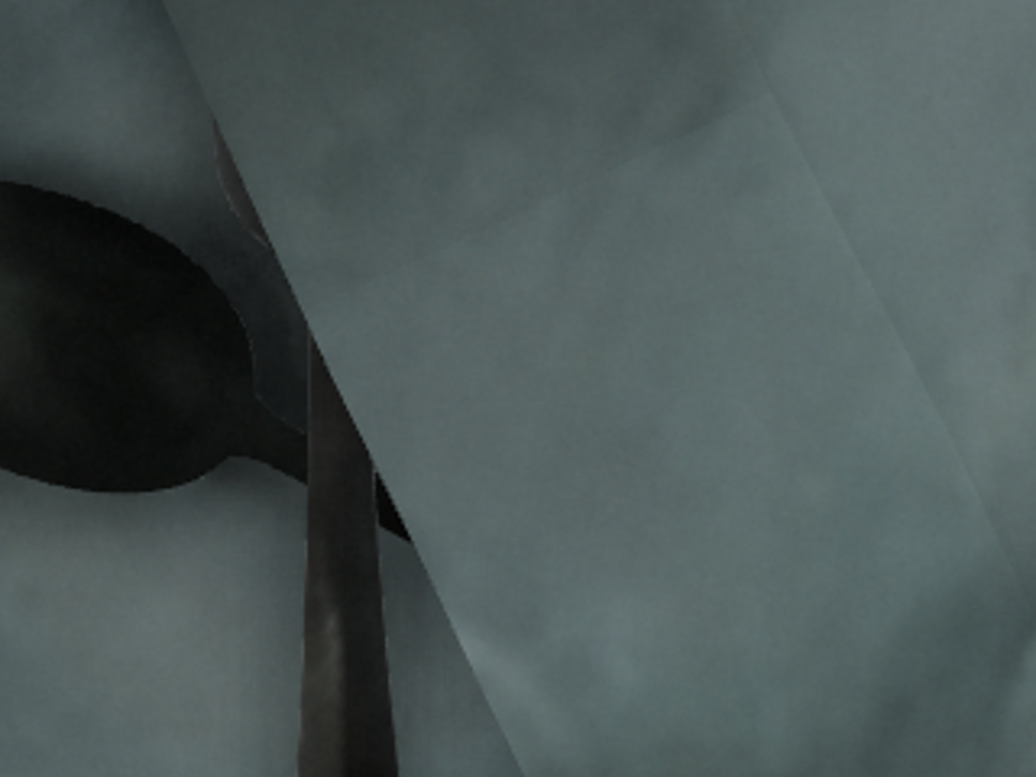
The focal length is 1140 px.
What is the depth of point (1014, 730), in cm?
11.2
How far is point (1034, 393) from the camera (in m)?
0.116
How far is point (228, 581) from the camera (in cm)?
14.4
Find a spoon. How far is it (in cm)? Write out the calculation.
Pixel: (59, 370)
Opposite edges: (27, 479), (95, 204)
Span in the image = √((95 - 27)² + (479 - 204)²) = 283 px
Physical span ≈ 3.4 cm
Distance from the camera = focal length · physical span / span in the image = 1140 · 3.4 / 283 = 13.7 cm
